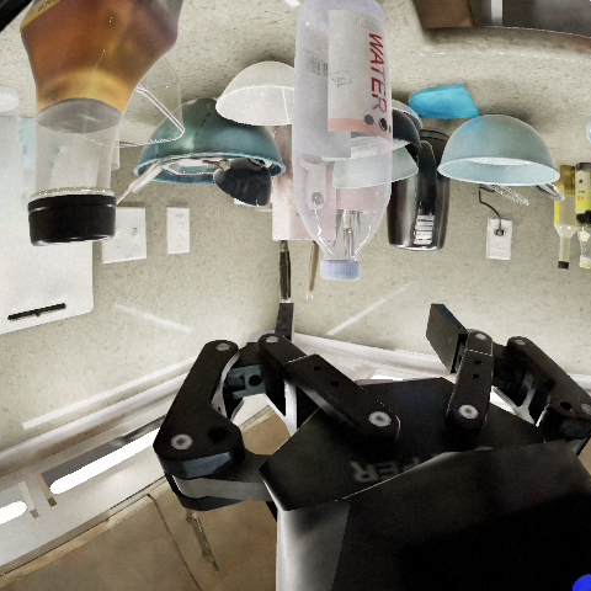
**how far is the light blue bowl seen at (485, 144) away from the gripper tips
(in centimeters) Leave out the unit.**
36.5

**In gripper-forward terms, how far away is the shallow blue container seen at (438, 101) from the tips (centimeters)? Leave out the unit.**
29.8

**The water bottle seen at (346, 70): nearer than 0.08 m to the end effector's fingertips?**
no

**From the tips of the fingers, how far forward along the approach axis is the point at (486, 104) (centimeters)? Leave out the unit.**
27.5

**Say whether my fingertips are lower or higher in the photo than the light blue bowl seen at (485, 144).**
lower

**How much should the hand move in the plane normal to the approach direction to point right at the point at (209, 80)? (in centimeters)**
16.1 to the left, 22.2 up

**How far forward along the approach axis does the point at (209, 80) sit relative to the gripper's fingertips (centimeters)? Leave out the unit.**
26.4

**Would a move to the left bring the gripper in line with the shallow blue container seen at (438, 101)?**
no

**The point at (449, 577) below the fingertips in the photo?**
yes

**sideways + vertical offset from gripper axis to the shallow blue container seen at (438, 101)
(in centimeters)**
17.0 to the right, 20.7 up

